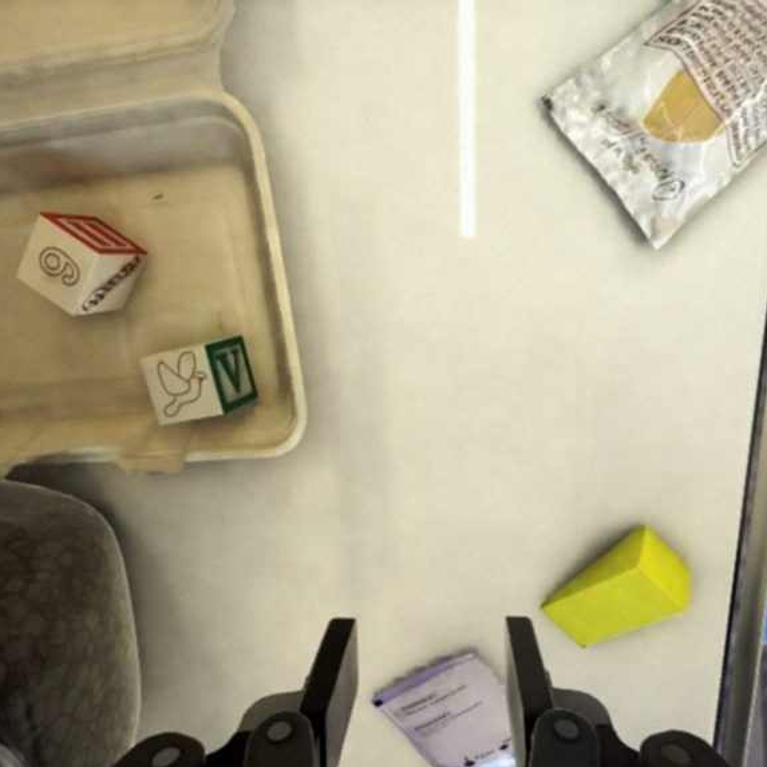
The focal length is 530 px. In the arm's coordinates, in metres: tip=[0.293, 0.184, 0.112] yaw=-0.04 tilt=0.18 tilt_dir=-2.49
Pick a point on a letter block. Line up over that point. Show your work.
Letter block: pixel (190, 374)
Where the gripper would land: (467, 493)
Error right in the picture ~ -0.112 m
Error up in the picture ~ 0.062 m
Picture right, in the arm's axes = (cos(yaw), sin(yaw)) = (cos(-0.04), sin(-0.04)) = (0.999, -0.040)
Picture up, in the arm's axes = (-sin(yaw), cos(yaw)) = (0.040, 0.999)
Move = error right * picture right + error up * picture up = -0.112 * (0.999, -0.040) + 0.062 * (0.040, 0.999) = (-0.109, 0.066) m
New position = tip + move = (0.293, 0.184) + (-0.109, 0.066) = (0.184, 0.250) m
Length of the move = sqrt((-0.109)**2 + 0.066**2) = 0.127 m
Lined up already (within 0.02 m)? 0.127 >= 0.02, so no
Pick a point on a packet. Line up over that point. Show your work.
Packet: pixel (702, 95)
Where the gripper would land: (467, 493)
Error right in the picture ~ 0.084 m
Error up in the picture ~ 0.165 m
Picture right, in the arm's axes = (cos(yaw), sin(yaw)) = (cos(-0.04), sin(-0.04)) = (0.999, -0.040)
Picture up, in the arm's axes = (-sin(yaw), cos(yaw)) = (0.040, 0.999)
Move = error right * picture right + error up * picture up = 0.084 * (0.999, -0.040) + 0.165 * (0.040, 0.999) = (0.091, 0.161) m
New position = tip + move = (0.293, 0.184) + (0.091, 0.161) = (0.384, 0.345) m
Length of the move = sqrt(0.091**2 + 0.161**2) = 0.185 m
Lined up already (within 0.02 m)? 0.185 >= 0.02, so no
